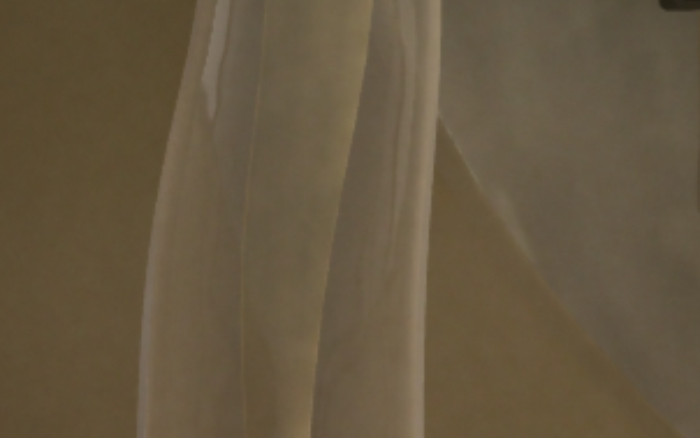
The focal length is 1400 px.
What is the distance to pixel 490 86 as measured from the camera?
336 millimetres

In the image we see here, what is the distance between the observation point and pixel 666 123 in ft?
1.219

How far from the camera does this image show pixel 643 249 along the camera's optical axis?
33.5 cm

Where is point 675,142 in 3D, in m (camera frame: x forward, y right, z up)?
(0.368, 0.085, 0.020)

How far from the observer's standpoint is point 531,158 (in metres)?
0.334

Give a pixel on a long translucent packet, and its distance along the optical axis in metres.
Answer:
[290, 202], 0.146 metres

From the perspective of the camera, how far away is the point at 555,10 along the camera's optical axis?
1.232 feet

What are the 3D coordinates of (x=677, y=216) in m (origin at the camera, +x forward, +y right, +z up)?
(0.349, 0.081, 0.001)

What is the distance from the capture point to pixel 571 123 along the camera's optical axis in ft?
1.167

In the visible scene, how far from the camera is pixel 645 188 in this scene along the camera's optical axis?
352 millimetres

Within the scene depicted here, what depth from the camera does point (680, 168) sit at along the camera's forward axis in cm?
36.2
